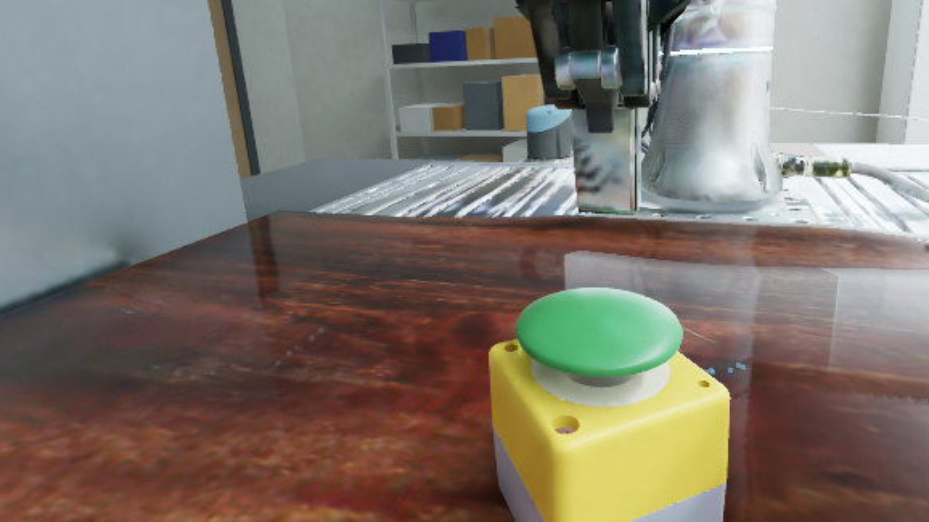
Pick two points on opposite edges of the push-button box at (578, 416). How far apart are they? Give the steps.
True size ≈ 9.0 cm
Edge pixels: (491, 416), (729, 416)
Apparent size = 729 - 491 = 238 px
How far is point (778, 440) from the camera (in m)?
0.258
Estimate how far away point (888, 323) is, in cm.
36.2
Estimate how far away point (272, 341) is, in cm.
37.6
